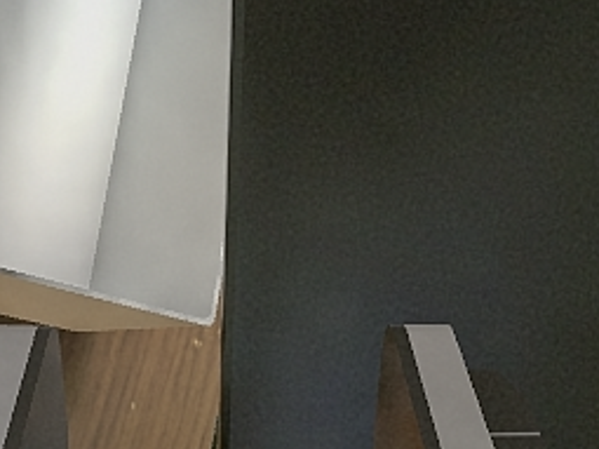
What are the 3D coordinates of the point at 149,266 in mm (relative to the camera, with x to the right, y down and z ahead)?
(-46, 13, 322)

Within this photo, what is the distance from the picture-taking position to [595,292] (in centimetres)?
16.1

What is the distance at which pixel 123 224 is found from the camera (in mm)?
343

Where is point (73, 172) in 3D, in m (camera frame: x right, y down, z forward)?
(-0.075, -0.017, 0.353)

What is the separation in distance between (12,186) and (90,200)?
0.03 m

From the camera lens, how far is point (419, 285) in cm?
15.9

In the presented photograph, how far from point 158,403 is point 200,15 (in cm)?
13.1

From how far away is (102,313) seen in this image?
0.969 feet

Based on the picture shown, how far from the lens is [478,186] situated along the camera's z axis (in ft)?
0.50

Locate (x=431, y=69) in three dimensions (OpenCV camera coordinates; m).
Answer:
(0.017, -0.020, 0.144)

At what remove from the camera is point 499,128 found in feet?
0.49

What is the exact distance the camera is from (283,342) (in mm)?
163

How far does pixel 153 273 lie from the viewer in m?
0.32

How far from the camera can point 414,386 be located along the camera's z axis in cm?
10.9
